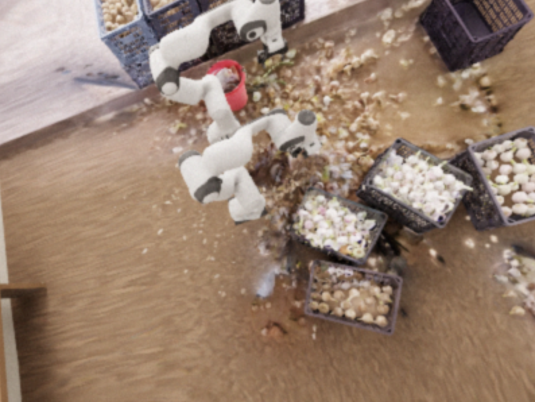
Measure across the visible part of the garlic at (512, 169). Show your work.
Physical size ≈ 36.6 cm
Edges: (500, 144), (534, 212)
Apparent size = √((534 - 500)² + (212 - 144)²) = 76 px
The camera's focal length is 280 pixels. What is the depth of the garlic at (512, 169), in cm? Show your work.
Distance = focal length · physical size / apparent size = 280 · 36.6 / 76 = 134.8 cm
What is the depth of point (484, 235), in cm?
150.4
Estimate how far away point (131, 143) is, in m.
2.140
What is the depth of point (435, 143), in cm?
160.3
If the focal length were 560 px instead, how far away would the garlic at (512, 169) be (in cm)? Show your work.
Distance = focal length · physical size / apparent size = 560 · 36.6 / 76 = 269.7 cm
